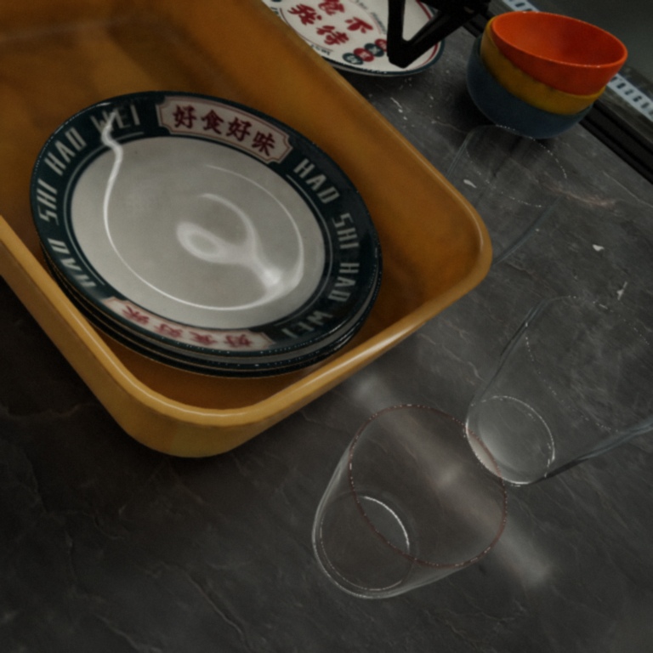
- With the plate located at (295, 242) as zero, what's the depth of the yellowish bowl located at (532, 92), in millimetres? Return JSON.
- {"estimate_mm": 133}
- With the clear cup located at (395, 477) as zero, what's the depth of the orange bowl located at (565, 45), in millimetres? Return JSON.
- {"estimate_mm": 273}
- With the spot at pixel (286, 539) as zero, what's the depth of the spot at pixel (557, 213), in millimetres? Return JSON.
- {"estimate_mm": 238}
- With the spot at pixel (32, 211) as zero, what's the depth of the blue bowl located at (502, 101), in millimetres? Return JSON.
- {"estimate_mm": 230}
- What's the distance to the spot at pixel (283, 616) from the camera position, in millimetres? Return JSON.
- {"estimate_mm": 332}
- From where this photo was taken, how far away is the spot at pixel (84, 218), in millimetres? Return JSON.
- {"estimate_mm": 395}
